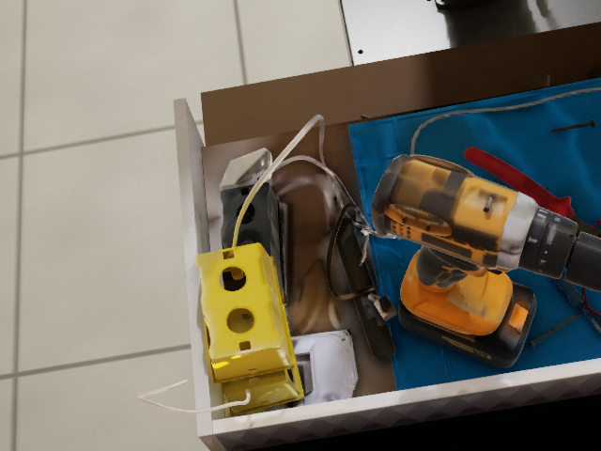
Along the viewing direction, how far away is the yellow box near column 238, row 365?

30.0 inches

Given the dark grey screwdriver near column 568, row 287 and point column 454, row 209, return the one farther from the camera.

the dark grey screwdriver near column 568, row 287

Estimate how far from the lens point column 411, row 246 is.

34.4 inches

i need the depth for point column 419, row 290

30.8 inches

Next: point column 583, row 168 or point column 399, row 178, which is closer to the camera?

point column 399, row 178

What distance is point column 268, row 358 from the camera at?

29.9 inches

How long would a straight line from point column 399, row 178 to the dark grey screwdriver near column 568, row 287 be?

10.1 inches

